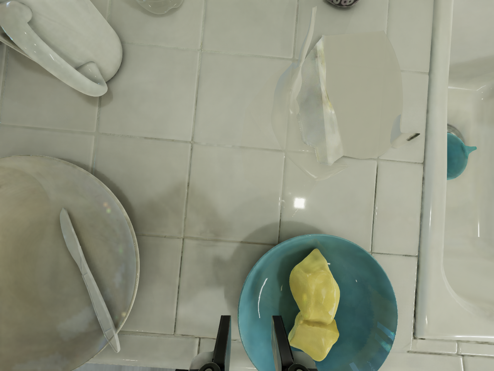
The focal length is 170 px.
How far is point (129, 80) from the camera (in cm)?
20.0
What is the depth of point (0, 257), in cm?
18.5
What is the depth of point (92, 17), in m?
0.16
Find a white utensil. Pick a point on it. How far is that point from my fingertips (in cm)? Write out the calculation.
Where the fingertips would meet: at (251, 328), depth ≈ 12.5 cm
White utensil: at (101, 310), depth ≈ 16.7 cm
Forward = object depth - fingertip depth = 16.7 - 12.5 = 4.2 cm
Right of the fingertips ≈ -14.6 cm
Down from the fingertips ≈ 1.7 cm
Total distance = √(forward² + right² + down²) = √(4.2² + (-14.6)² + 1.7²) = 15.3 cm
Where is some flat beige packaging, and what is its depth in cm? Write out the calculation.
Location: (370, 93)
Edges: (330, 35), (367, 158)
Apparent span = √((367 - 330)² + (158 - 35)²) = 128 px
Physical span ≈ 15.4 cm
Distance = focal length × physical span / apparent span = 170 × 15.4 / 128 = 20.5 cm
